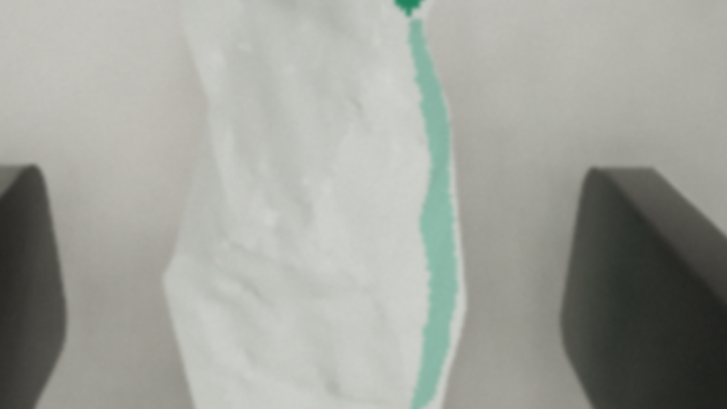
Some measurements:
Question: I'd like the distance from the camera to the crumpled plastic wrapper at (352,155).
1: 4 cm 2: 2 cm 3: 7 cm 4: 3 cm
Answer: 3: 7 cm

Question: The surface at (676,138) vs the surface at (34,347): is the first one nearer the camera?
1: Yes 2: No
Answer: 2: No

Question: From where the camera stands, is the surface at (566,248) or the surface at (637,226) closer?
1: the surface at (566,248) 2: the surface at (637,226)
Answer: 2: the surface at (637,226)

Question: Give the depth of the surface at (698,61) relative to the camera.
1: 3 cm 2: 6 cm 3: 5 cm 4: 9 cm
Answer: 4: 9 cm

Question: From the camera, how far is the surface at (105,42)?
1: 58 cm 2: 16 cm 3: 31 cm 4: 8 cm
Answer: 4: 8 cm

